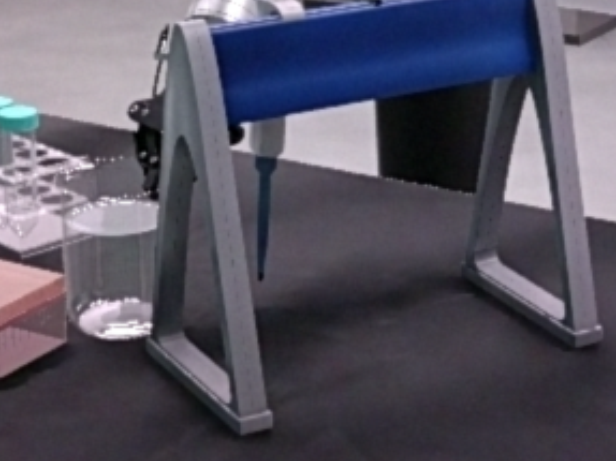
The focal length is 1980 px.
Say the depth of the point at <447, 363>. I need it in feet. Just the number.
4.7

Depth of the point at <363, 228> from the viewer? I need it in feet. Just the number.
5.6

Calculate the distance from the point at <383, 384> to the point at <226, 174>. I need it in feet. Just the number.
0.7

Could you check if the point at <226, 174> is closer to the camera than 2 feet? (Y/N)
N.

